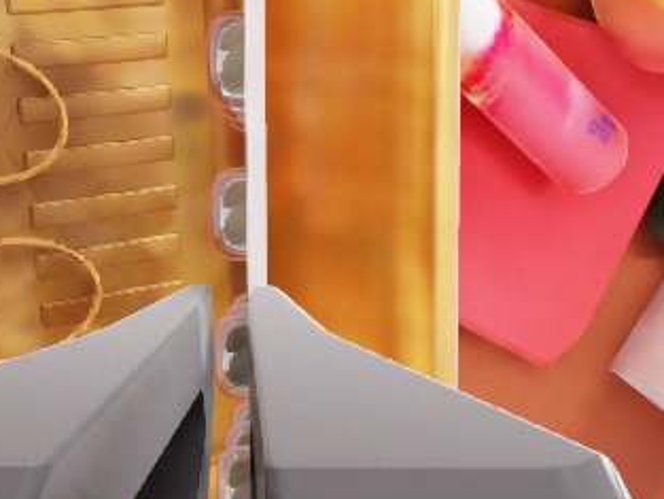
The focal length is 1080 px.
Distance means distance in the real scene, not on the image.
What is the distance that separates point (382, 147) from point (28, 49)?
67 mm

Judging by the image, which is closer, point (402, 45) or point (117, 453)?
point (117, 453)

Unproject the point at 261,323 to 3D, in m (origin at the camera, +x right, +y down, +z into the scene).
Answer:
(-0.007, 0.007, 0.100)

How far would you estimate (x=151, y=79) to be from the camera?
0.21 metres

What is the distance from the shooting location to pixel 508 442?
0.06 m

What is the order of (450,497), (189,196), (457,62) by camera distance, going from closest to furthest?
(450,497)
(457,62)
(189,196)

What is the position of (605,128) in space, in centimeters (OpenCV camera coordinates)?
(5.9, -2.6, 23.6)

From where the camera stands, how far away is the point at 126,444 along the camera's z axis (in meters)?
0.08

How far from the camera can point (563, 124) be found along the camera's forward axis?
0.23m

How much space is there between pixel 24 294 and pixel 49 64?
44 mm

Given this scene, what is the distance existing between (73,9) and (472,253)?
4.20 inches

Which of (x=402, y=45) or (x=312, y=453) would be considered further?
(x=402, y=45)

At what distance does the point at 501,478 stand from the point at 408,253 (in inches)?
5.54

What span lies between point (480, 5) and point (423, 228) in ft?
0.17

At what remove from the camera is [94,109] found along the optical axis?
0.662 ft

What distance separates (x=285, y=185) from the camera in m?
0.21

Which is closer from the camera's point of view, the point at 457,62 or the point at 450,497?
the point at 450,497

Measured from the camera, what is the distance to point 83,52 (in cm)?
19.8

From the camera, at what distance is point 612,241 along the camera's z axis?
27.0 cm

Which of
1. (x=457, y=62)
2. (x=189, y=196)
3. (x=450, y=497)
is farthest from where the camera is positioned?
(x=189, y=196)

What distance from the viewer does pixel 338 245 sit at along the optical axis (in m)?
0.21

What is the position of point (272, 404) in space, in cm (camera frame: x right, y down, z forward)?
(-0.4, 1.0, 6.9)

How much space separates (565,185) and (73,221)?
11.0 centimetres
